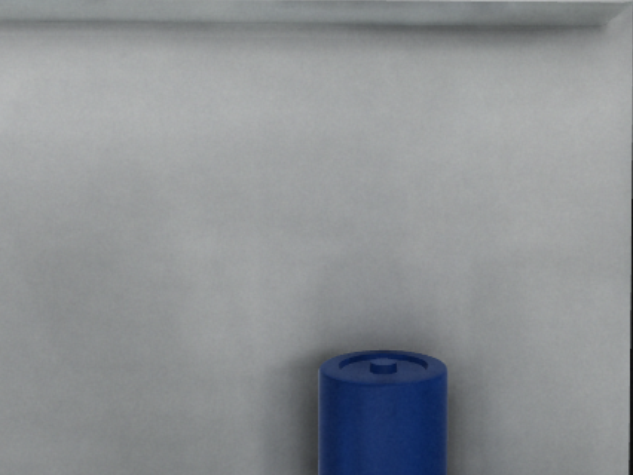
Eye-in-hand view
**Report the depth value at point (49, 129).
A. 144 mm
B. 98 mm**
B

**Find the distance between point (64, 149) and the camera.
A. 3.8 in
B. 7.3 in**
A

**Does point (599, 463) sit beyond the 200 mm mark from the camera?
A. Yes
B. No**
B

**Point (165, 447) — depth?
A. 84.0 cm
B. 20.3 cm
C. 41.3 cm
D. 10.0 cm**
D

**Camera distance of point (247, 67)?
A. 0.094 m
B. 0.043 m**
A

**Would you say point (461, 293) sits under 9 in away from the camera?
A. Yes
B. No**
A

